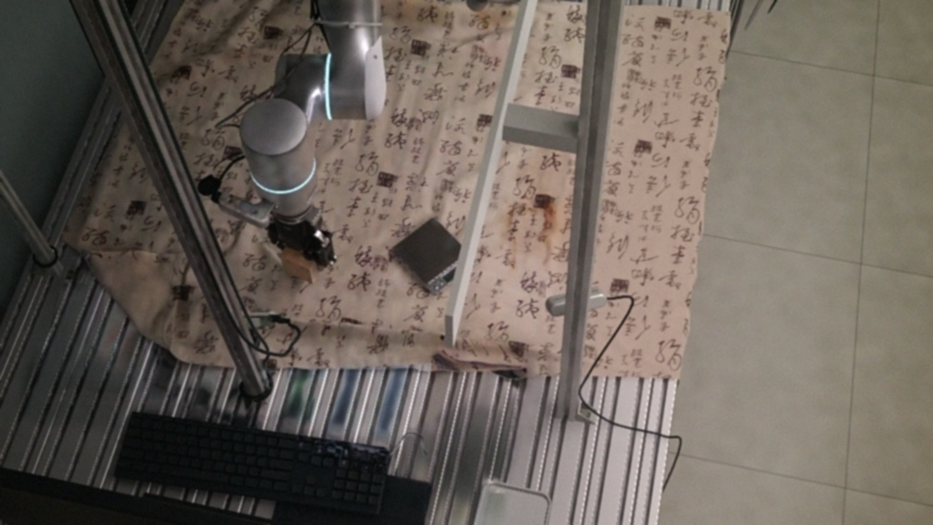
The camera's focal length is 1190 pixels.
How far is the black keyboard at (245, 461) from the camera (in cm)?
201.9
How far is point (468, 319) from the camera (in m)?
2.137
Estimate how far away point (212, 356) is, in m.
2.103
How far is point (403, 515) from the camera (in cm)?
197.7
